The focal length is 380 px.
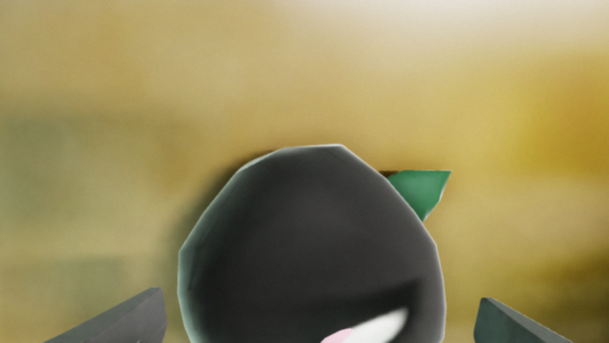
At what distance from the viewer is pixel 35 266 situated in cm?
15.6

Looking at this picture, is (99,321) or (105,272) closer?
(99,321)

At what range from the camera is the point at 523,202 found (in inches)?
6.10

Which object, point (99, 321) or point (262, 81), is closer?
point (99, 321)

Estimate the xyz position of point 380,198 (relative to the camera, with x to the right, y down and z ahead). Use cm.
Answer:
(2.3, 0.8, 11.7)

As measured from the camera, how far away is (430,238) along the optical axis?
0.133m

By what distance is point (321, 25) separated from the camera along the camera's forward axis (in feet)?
0.425

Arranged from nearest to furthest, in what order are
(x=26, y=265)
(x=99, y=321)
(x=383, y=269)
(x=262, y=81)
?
(x=99, y=321), (x=383, y=269), (x=262, y=81), (x=26, y=265)

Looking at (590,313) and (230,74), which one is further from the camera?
(590,313)

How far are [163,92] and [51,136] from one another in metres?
0.045

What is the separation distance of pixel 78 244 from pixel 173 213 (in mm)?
42

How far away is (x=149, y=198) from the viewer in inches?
5.82

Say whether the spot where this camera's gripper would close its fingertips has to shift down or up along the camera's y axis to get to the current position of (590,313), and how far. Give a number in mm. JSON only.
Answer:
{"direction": "down", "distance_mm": 26}

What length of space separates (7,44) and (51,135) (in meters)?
0.032

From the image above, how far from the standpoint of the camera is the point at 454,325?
175 mm

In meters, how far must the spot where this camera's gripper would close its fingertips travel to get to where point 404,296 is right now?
0.032

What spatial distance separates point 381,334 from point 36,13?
0.157 meters

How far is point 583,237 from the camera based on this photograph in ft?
0.531

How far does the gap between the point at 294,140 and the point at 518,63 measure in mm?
85

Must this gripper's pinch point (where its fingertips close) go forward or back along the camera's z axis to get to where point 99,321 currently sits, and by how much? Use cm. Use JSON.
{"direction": "back", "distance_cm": 2.6}

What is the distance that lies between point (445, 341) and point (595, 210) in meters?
0.087

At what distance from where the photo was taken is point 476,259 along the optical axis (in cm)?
16.3

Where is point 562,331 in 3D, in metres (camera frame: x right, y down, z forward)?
(0.122, 0.075, 0.179)

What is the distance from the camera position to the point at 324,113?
14.0 cm

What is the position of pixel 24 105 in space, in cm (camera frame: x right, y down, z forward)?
(-9.9, -2.3, 13.4)

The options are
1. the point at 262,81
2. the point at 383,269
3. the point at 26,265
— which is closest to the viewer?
the point at 383,269

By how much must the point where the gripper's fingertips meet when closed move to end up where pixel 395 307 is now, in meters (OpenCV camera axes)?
(0.025, 0.005, 0.014)
